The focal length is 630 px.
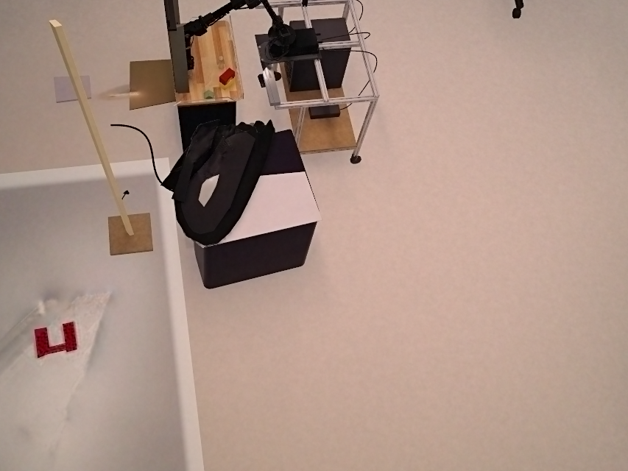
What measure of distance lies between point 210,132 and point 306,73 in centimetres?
68.9

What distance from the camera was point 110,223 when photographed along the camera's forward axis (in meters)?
2.731

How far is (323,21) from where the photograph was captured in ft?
9.028

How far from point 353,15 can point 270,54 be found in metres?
0.433

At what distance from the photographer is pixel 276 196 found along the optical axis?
2.353m

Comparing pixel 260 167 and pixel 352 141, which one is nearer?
pixel 260 167

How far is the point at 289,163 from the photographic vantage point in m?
2.423

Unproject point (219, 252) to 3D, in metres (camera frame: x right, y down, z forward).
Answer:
(-0.352, 0.062, 2.343)

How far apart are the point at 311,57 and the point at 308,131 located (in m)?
0.406

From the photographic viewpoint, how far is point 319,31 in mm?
2727

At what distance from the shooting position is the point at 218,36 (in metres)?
2.565

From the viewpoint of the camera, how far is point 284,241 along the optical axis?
2443mm

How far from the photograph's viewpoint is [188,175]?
229.0 cm

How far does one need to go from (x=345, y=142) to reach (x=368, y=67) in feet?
1.310

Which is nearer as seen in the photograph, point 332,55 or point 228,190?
point 228,190

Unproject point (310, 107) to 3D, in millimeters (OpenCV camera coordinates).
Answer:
(-17, -585, 2879)

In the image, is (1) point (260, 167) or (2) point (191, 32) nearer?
(2) point (191, 32)

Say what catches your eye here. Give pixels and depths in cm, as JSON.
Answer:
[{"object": "storage bin", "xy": [285, 210], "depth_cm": 233.4}]
